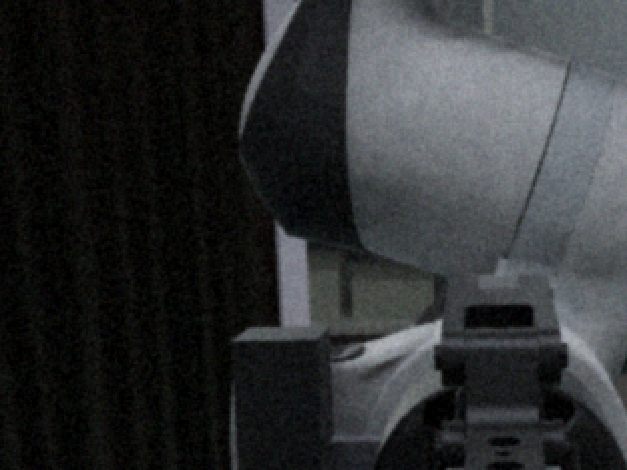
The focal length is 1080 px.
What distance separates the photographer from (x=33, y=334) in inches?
37.21

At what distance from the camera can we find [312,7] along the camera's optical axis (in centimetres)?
39.1

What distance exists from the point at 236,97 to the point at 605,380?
71.0 cm

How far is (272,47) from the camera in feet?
1.34

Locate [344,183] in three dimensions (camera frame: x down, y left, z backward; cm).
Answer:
(-1.8, -1.2, -39.3)

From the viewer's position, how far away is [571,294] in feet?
1.27

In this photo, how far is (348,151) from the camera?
0.39 m

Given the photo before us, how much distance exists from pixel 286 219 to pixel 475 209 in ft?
0.24

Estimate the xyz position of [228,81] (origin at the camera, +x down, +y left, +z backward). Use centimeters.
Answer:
(-13.6, 7.3, -99.7)

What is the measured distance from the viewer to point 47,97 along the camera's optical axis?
92.6cm

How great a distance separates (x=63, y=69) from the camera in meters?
0.93

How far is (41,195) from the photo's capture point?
0.93 metres

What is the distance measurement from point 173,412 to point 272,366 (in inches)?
28.14

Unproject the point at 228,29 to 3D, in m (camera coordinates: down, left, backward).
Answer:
(-0.180, 0.072, -0.990)

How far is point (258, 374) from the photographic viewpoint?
32.1 centimetres
